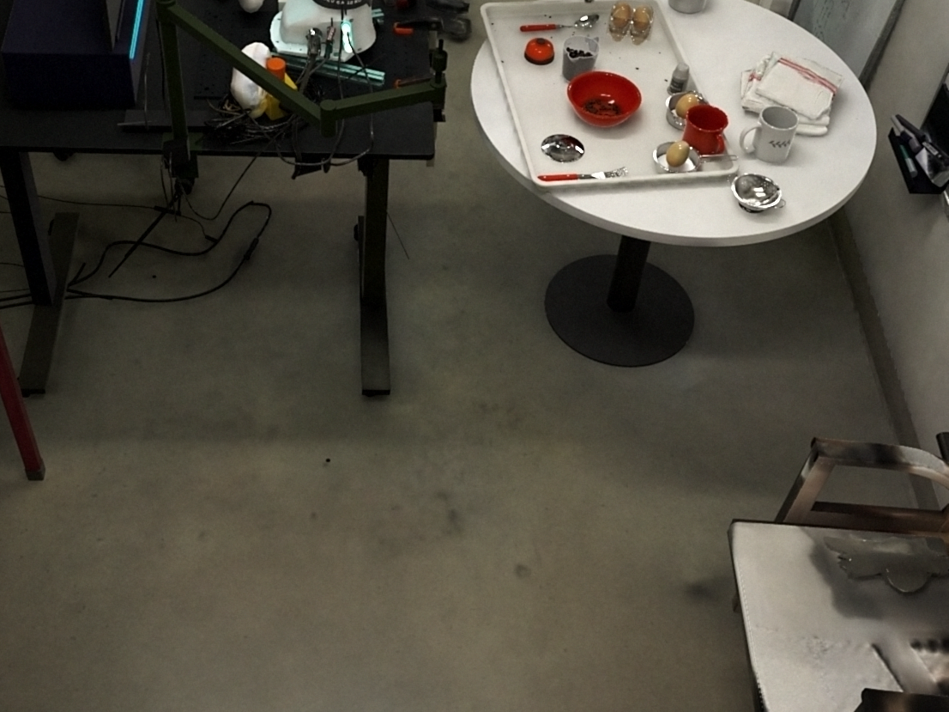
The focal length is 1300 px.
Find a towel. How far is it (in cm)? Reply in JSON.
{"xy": [811, 90], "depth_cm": 286.2}
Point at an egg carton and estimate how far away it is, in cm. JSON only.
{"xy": [632, 21], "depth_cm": 301.3}
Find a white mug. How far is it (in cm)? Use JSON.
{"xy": [773, 146], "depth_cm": 276.2}
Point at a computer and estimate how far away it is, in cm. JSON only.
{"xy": [82, 48], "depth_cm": 257.3}
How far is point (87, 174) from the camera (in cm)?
373.2
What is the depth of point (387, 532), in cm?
297.0
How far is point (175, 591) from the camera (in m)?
2.841
